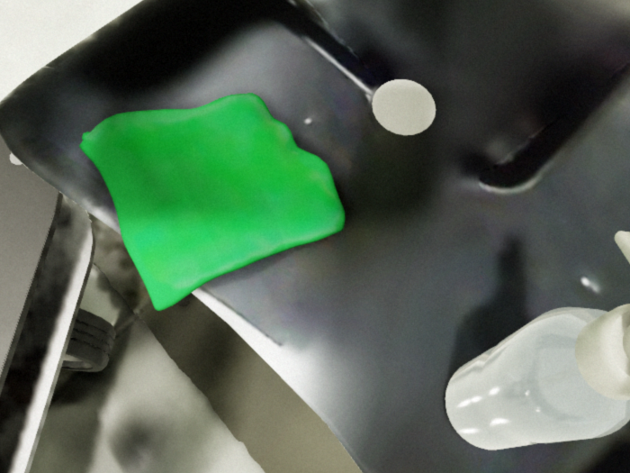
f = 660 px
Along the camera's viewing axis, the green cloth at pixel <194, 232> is fourteen inches out.
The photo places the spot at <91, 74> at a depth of sixteen inches.
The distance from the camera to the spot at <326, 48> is seventeen inches.
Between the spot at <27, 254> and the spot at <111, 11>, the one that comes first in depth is the spot at <27, 254>.
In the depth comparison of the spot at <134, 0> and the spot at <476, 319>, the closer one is the spot at <476, 319>.
